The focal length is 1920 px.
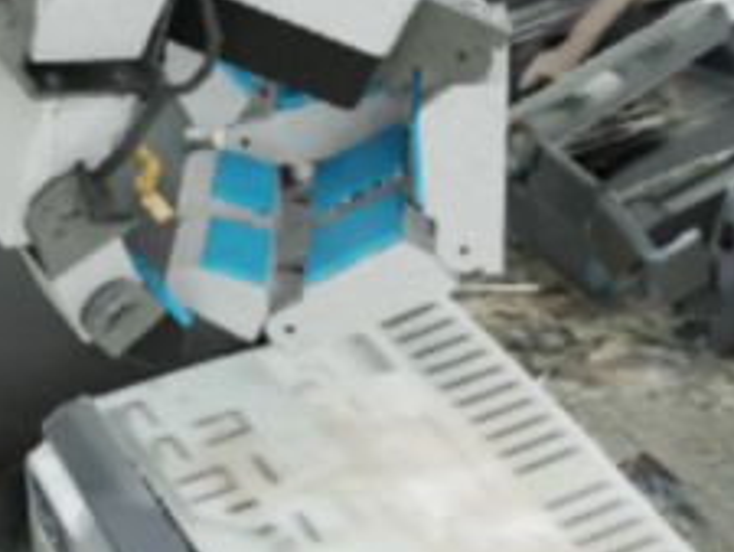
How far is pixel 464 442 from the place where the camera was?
0.559 m

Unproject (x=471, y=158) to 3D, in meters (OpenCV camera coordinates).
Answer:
(0.027, -0.031, 0.501)

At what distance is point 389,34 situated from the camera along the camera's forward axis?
47.2cm

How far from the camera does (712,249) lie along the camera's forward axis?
63.4 centimetres

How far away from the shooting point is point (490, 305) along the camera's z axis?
2.282 ft

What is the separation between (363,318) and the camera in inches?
21.14

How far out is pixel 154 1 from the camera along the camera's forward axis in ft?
1.440

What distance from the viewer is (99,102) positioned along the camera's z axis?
0.444 meters

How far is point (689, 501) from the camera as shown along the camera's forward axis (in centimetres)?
61.8

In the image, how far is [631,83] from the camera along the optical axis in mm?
724
